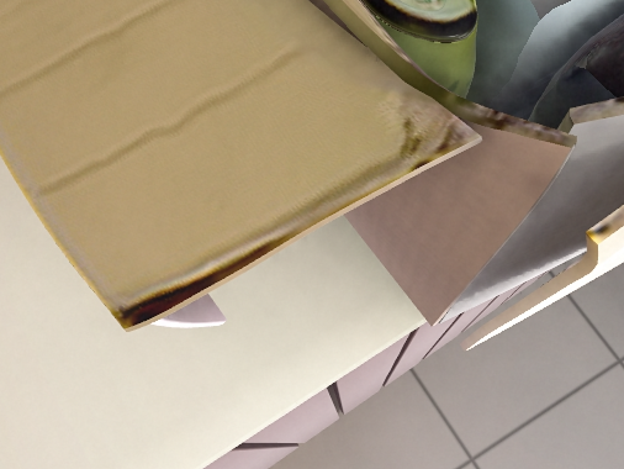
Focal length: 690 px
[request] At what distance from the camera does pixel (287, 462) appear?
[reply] approx. 132.0 cm
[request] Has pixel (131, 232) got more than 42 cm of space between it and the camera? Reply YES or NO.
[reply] NO
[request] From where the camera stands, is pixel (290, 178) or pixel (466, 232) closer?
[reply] pixel (290, 178)
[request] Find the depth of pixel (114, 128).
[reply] approx. 20.8 cm
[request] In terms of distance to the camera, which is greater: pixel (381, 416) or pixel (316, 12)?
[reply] pixel (381, 416)
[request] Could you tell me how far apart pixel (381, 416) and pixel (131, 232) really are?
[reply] approx. 120.5 cm
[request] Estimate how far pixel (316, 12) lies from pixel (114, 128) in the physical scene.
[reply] approx. 7.1 cm
